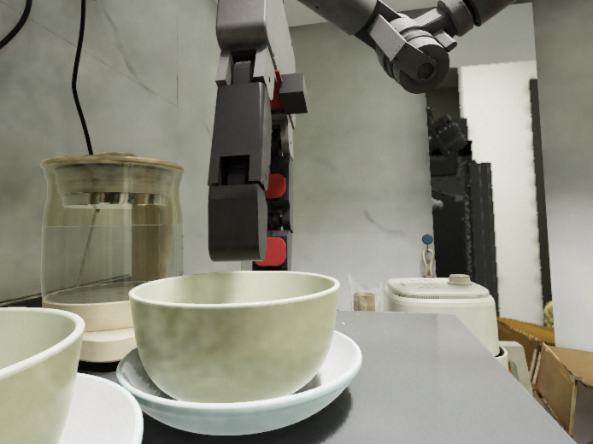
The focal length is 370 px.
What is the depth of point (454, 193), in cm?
102.8
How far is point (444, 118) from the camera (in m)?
1.04
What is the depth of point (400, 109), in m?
1.08
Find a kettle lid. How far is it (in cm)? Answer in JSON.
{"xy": [106, 157], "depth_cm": 35.7}
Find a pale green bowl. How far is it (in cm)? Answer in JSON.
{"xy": [238, 313], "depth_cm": 20.3}
